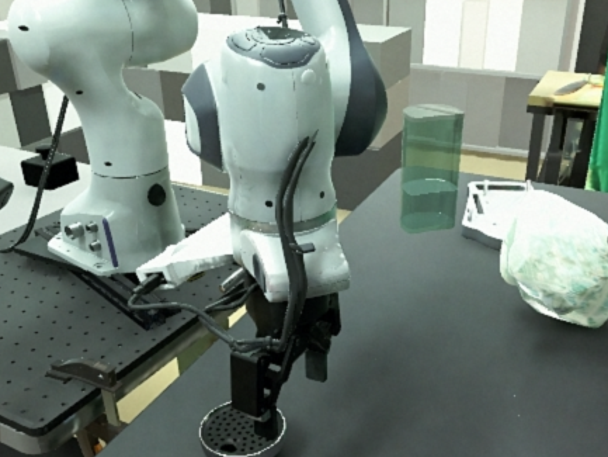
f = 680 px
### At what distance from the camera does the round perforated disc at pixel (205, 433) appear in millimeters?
approximately 698 mm

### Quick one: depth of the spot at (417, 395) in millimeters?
approximately 793 mm

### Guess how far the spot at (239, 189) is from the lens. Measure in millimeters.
approximately 529 mm

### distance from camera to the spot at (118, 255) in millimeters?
approximately 1008 mm

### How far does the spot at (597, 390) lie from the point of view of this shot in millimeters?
approximately 789 mm

